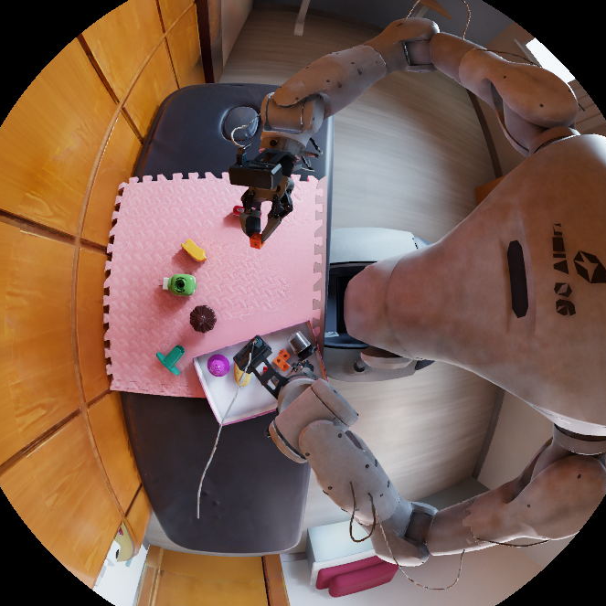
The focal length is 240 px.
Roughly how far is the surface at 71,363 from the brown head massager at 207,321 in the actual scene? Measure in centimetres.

35.1 cm

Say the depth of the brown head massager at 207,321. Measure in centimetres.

53.1 cm

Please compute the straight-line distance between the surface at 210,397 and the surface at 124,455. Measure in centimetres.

40.4 cm

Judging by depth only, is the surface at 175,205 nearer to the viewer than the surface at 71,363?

no

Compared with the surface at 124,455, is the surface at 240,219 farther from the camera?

no

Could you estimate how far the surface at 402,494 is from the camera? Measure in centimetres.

134.6 cm

